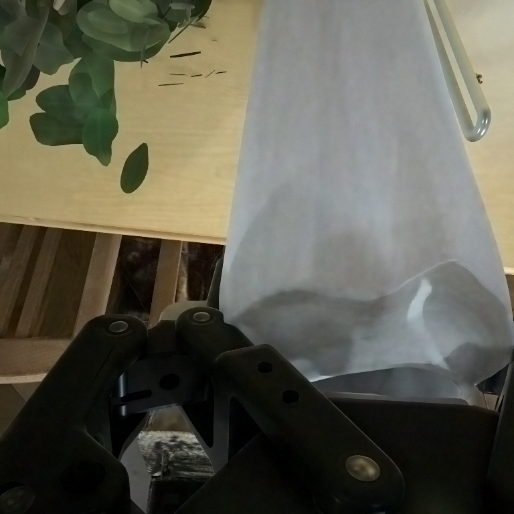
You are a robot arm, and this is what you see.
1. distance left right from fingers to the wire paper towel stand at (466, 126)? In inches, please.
right by 2.4 inches
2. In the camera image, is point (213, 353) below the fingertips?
yes
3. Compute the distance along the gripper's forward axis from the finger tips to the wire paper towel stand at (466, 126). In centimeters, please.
6.1 centimeters
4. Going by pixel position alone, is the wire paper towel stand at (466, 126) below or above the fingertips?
above
